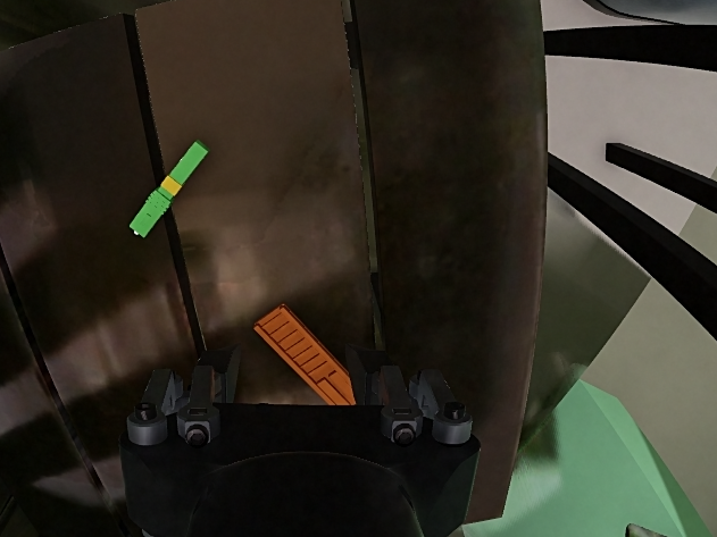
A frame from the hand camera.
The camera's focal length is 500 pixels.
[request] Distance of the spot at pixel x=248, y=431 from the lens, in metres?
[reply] Roughly 0.120 metres.
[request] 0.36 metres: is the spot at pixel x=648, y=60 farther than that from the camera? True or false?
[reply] false
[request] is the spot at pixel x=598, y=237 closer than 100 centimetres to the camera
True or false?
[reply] true
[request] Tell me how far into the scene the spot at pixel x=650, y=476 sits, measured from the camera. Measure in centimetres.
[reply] That's 53.7 centimetres.
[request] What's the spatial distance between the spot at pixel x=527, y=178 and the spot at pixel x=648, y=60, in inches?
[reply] My estimate is 5.4 inches.
